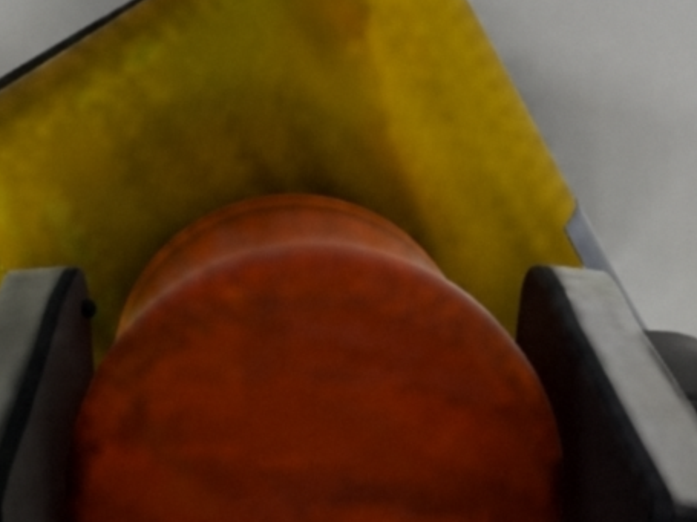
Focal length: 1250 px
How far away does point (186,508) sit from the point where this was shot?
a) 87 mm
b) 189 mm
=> a)
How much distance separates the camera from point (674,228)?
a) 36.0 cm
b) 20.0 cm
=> b)
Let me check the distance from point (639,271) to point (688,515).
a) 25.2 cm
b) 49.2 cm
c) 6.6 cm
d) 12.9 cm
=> d)
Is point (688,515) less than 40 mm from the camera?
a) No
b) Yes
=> a)
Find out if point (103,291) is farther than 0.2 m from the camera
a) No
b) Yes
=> a)
